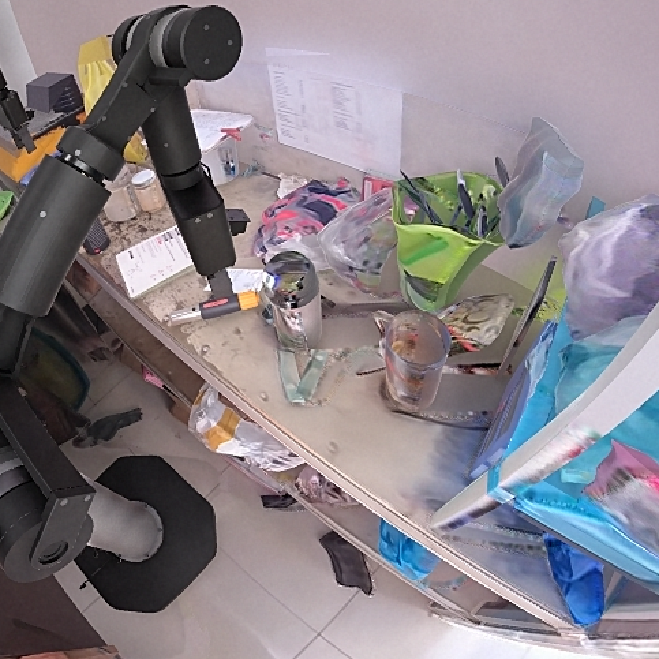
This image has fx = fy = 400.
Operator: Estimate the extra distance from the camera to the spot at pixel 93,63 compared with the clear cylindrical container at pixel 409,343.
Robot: around 27.7 cm
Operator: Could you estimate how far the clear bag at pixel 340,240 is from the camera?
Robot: around 62.7 cm
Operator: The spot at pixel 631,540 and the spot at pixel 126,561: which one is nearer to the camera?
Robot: the spot at pixel 631,540
